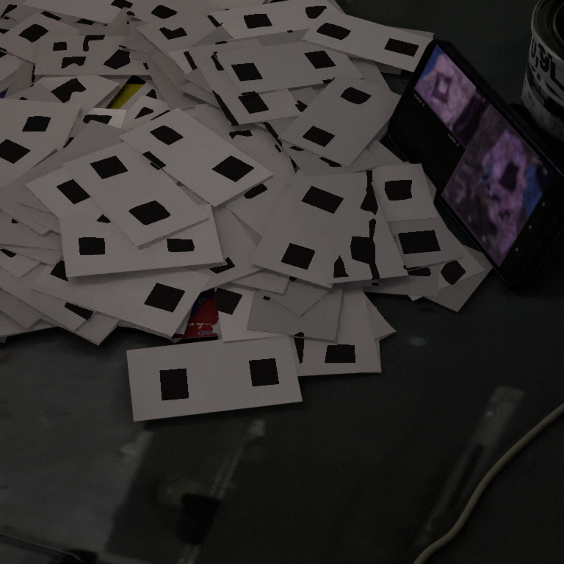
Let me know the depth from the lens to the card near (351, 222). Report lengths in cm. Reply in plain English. Somewhere near 82.1 centimeters.
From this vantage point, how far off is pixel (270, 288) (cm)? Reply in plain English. Depth: 78.3 centimeters.
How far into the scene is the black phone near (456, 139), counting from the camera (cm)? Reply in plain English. Approximately 83.9 centimeters.
